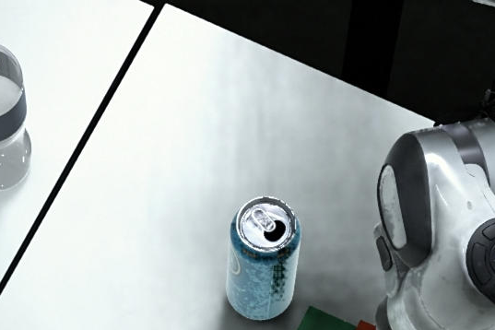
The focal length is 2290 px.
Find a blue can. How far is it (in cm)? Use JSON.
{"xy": [261, 234], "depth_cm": 205.8}
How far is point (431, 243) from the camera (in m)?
1.860
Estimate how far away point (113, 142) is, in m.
2.270
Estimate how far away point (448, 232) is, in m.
1.841
